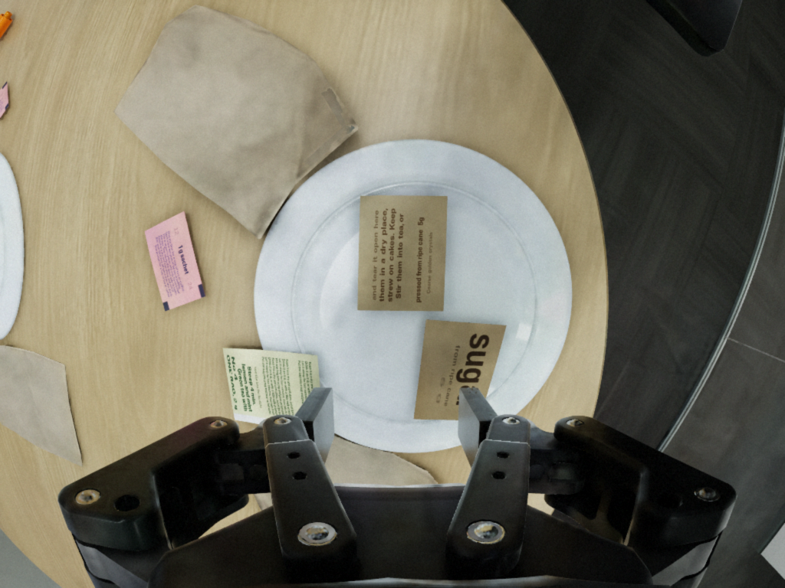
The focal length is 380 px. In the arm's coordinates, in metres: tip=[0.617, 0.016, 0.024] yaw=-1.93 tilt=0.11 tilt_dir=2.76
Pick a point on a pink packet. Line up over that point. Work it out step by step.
Pink packet: at (172, 275)
Going straight down, the gripper lands at: (395, 361)
Gap right in the picture ≈ -0.137 m
Gap up in the picture ≈ 0.049 m
Picture right, in the arm's axes = (cos(yaw), sin(yaw)) = (cos(-1.93), sin(-1.93)) = (-0.352, -0.936)
Picture up, in the arm's axes = (-sin(yaw), cos(yaw)) = (0.936, -0.352)
Move = gap right · picture right + gap up · picture up = -0.137 · (-0.352, -0.936) + 0.049 · (0.936, -0.352) = (0.094, 0.111) m
New position = tip + move = (0.617, 0.016) + (0.094, 0.111) = (0.711, 0.127) m
Distance to move = √(0.094² + 0.111²) = 0.145 m
Lined up already (within 0.02 m)? 0.145 ≥ 0.02, so no
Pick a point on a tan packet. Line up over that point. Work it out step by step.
Tan packet: at (412, 258)
Going straight down, the gripper lands at: (395, 361)
Gap right in the picture ≈ 0.010 m
Gap up in the picture ≈ 0.057 m
Picture right, in the arm's axes = (cos(yaw), sin(yaw)) = (cos(-1.93), sin(-1.93)) = (-0.352, -0.936)
Picture up, in the arm's axes = (-sin(yaw), cos(yaw)) = (0.936, -0.352)
Move = gap right · picture right + gap up · picture up = 0.010 · (-0.352, -0.936) + 0.057 · (0.936, -0.352) = (0.050, -0.029) m
New position = tip + move = (0.617, 0.016) + (0.050, -0.029) = (0.667, -0.013) m
Distance to move = √(0.050² + (-0.029)²) = 0.058 m
Lined up already (within 0.02 m)? 0.058 ≥ 0.02, so no
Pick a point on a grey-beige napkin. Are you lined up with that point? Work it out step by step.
Grey-beige napkin: at (249, 119)
Going straight down, the gripper lands at: (395, 361)
Gap right in the picture ≈ -0.082 m
Gap up in the picture ≈ 0.138 m
Picture right, in the arm's axes = (cos(yaw), sin(yaw)) = (cos(-1.93), sin(-1.93)) = (-0.352, -0.936)
Picture up, in the arm's axes = (-sin(yaw), cos(yaw)) = (0.936, -0.352)
Move = gap right · picture right + gap up · picture up = -0.082 · (-0.352, -0.936) + 0.138 · (0.936, -0.352) = (0.158, 0.028) m
New position = tip + move = (0.617, 0.016) + (0.158, 0.028) = (0.775, 0.044) m
Distance to move = √(0.158² + 0.028²) = 0.160 m
Lined up (within 0.02 m)? 0.160 ≥ 0.02, so no
